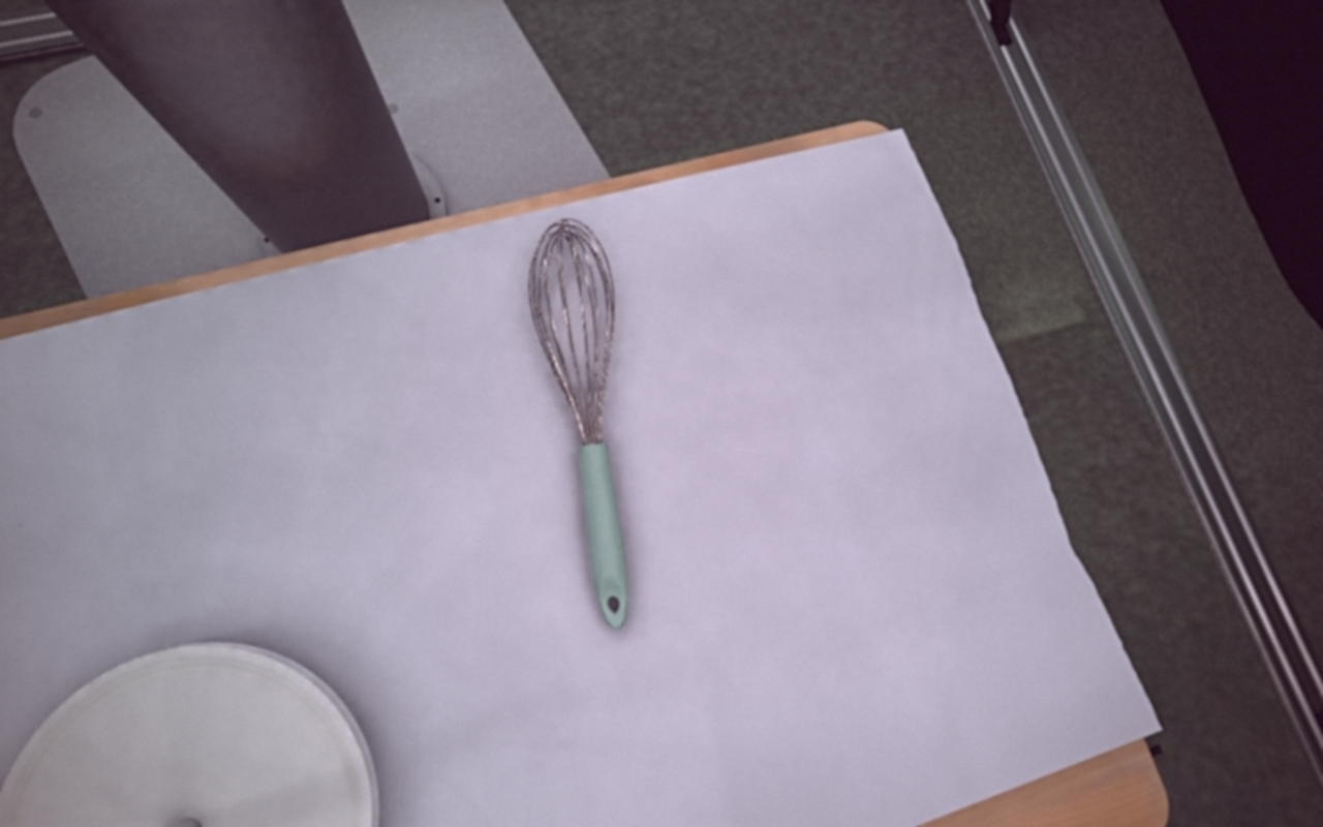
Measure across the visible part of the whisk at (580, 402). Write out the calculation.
True size ≈ 27.5 cm
Edge pixels: (564, 219), (599, 605)
Apparent size = √((599 − 564)² + (605 − 219)²) = 388 px
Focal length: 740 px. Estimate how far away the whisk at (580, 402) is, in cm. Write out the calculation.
Depth = focal length × true size / apparent size = 740 × 27.5 / 388 = 52.4 cm
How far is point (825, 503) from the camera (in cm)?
54.7
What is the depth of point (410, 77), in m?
0.84
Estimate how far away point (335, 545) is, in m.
0.51
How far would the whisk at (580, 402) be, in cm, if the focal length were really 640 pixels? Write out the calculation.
Depth = focal length × true size / apparent size = 640 × 27.5 / 388 = 45.4 cm
